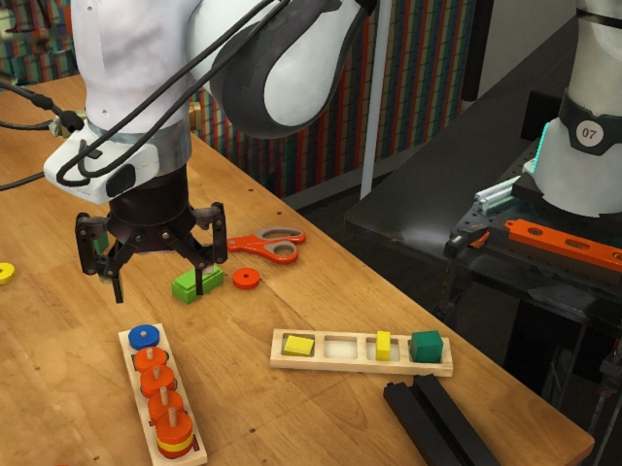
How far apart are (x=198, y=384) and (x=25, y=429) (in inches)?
7.43

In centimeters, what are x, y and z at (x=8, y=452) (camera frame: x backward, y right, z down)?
(-79.0, -31.2, 22.7)

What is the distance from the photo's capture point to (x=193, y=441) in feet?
2.61

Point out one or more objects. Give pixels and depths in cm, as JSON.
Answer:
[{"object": "yellow block", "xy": [293, 349], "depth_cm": 90.9}, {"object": "orange spirit level", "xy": [510, 229], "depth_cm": 101.2}, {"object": "black slab", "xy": [449, 434], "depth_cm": 81.7}, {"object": "orange ring", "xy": [173, 433], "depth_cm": 76.4}]

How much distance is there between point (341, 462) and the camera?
795 mm

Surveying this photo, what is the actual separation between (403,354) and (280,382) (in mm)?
150

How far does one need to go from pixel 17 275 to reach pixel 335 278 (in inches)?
16.85

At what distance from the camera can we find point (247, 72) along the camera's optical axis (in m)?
0.56

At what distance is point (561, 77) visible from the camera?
1313 millimetres

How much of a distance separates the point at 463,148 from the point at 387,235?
300 millimetres

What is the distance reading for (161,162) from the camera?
65.5cm

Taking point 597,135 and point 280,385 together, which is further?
point 597,135

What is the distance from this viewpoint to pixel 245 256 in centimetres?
107.8

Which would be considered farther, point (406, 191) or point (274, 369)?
point (406, 191)

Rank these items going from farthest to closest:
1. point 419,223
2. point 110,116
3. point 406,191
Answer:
point 406,191, point 419,223, point 110,116

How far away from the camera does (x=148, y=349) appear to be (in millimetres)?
872

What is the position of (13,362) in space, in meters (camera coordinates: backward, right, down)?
(-0.895, -0.348, 0.151)

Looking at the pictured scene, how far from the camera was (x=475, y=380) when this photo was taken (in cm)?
89.8
